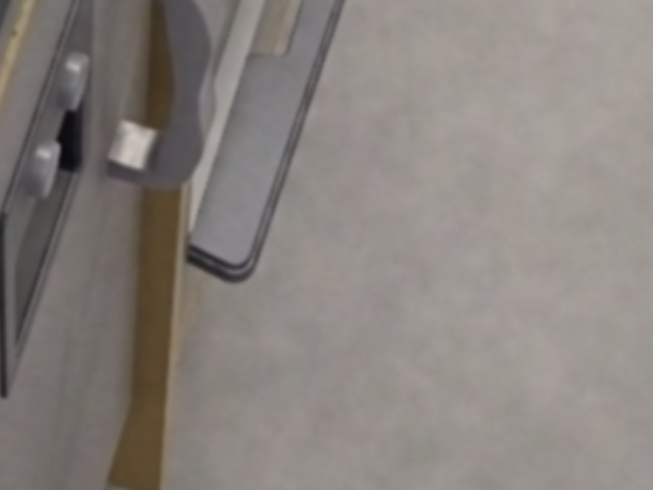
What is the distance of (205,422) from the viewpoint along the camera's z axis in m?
1.963

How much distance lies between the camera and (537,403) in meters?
1.981

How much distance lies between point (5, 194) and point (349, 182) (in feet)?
2.644

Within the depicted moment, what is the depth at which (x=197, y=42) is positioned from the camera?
4.547 feet

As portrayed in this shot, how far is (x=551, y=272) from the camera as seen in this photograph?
2.016m

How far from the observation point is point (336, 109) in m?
2.052

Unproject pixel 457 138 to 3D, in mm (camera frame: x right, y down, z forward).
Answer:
(72, -58, 2049)

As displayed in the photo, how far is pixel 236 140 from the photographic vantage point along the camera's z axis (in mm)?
1823

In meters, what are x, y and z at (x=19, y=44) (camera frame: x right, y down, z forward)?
(-0.096, -0.063, 1.181)

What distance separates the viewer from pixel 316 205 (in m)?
2.025

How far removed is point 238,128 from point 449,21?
286 millimetres

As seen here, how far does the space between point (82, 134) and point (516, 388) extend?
655mm

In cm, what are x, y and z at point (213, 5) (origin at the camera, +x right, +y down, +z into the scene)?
(-4.1, -8.8, 137.8)

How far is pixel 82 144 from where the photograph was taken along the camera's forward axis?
137.5 cm

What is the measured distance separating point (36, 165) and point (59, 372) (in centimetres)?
27.0

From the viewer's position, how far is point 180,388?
197.1 centimetres
